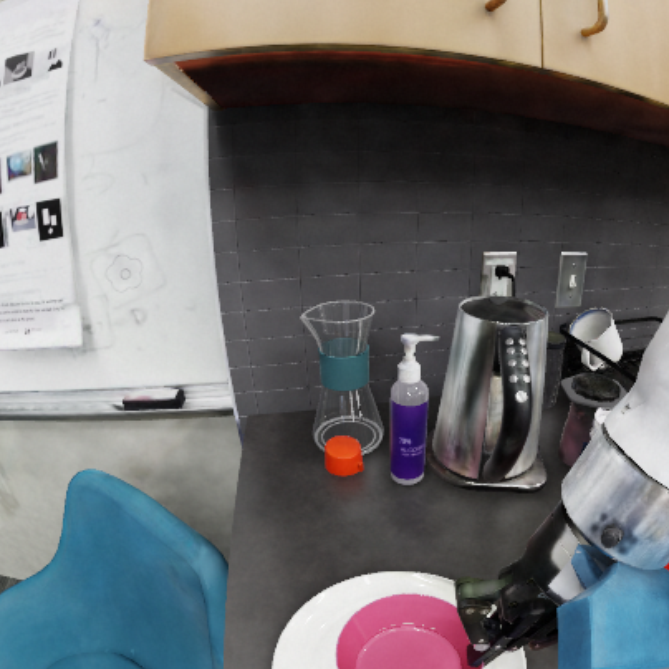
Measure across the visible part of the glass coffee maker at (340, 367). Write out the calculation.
True size ≈ 19.8 cm
Endpoints: (335, 301), (347, 436)
Apparent size = √((347 − 335)² + (436 − 301)²) = 136 px
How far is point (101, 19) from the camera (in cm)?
49.3
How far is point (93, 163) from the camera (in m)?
0.595
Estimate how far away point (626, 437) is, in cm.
17.7
